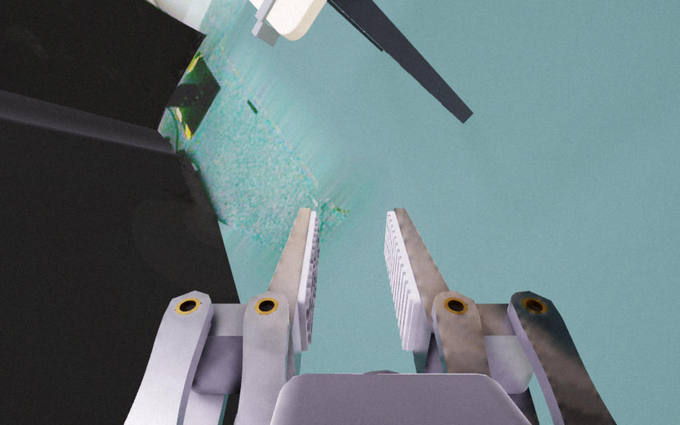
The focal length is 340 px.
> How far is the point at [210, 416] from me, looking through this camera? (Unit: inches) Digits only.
3.6
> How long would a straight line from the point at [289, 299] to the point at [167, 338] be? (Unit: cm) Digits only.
3.1
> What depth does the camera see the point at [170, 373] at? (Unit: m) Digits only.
0.069
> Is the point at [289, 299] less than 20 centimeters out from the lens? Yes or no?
Yes.
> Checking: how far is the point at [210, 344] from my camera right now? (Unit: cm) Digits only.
8.5
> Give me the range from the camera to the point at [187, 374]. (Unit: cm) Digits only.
6.9
